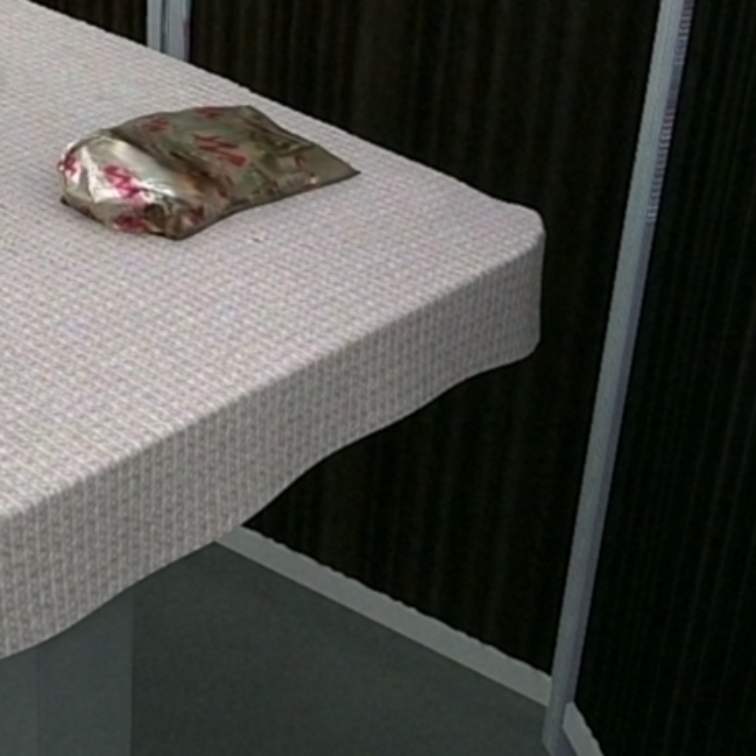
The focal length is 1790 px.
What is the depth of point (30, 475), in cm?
91.8
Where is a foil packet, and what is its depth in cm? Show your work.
Pixel: (176, 163)
Endpoints: (67, 207), (298, 135)
Span in the image = sqrt((298 - 67)^2 + (207 - 135)^2) = 242 px
Physical span: about 17.2 cm
Depth = focal length * physical span / span in the image = 1790 * 17.2 / 242 = 127.2 cm
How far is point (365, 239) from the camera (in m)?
1.165
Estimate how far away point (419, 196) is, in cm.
122.5
